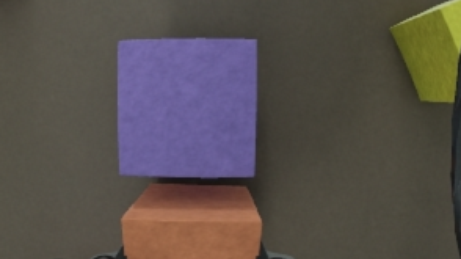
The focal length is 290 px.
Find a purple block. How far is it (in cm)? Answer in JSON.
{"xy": [203, 101], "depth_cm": 12.1}
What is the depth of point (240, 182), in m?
0.192
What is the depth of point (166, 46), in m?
0.116
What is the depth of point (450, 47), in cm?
11.8
